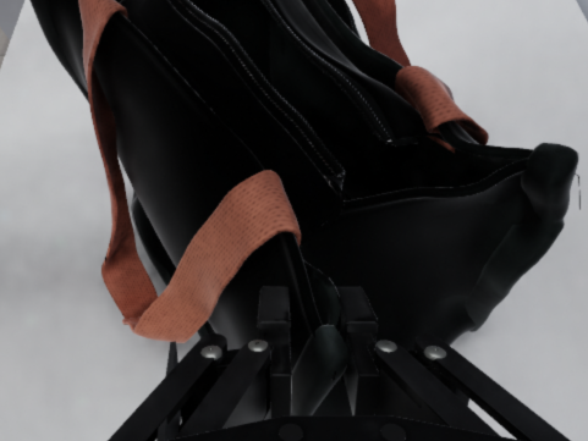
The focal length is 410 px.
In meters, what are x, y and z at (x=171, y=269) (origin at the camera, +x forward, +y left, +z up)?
(0.287, 0.087, -0.035)

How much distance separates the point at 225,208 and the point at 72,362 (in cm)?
21.6

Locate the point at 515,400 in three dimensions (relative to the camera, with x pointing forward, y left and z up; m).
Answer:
(0.076, -0.040, -0.033)

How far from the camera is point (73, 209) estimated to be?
334 millimetres

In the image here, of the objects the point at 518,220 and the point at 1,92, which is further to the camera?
the point at 1,92

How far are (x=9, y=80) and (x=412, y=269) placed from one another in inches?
17.02

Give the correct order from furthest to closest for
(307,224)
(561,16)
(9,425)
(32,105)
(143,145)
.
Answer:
(561,16)
(32,105)
(9,425)
(143,145)
(307,224)

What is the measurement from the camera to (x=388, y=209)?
14.6 centimetres

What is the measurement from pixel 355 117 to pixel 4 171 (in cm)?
30.8

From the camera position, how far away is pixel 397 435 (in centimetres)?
6.3

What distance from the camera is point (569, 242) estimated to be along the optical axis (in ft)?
1.050

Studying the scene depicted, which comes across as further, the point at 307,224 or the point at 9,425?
the point at 9,425

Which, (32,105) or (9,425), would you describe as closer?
(9,425)

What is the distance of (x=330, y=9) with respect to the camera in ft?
0.527

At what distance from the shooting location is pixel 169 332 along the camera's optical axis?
0.636 ft

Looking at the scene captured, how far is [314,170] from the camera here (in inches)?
5.29

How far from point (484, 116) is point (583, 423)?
0.248m

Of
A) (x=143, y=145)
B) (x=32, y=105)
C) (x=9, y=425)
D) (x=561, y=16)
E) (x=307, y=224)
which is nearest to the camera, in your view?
(x=307, y=224)

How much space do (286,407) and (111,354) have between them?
234mm

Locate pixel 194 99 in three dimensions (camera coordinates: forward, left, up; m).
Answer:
(0.148, 0.035, 0.043)

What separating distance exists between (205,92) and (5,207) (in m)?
0.277

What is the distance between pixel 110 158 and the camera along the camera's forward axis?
207 millimetres

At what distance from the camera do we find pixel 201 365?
8.2cm
